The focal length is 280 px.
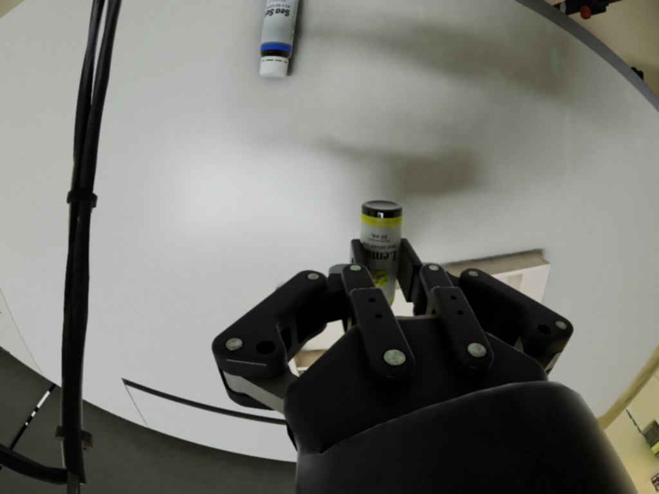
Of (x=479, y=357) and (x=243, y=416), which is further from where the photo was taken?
(x=243, y=416)

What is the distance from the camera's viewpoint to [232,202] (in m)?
0.236

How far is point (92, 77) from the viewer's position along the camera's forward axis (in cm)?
6.7

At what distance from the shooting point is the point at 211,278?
26.7cm

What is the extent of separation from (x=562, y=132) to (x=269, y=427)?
54.7 centimetres

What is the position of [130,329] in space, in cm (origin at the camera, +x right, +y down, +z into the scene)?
(-26.5, 11.0, 30.4)

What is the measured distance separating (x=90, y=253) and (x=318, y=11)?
352 mm

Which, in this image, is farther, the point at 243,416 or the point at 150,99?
the point at 243,416

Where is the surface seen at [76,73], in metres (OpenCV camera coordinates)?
(-0.267, -0.183, 0.174)

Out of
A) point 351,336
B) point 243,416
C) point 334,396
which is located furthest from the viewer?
point 243,416

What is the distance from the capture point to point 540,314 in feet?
0.288

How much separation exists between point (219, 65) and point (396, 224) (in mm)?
189

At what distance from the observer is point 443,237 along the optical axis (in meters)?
0.248

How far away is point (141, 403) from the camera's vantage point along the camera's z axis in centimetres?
38.3

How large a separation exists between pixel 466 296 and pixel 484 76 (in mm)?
194

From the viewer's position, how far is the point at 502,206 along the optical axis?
0.767 feet

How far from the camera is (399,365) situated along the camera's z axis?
0.067m
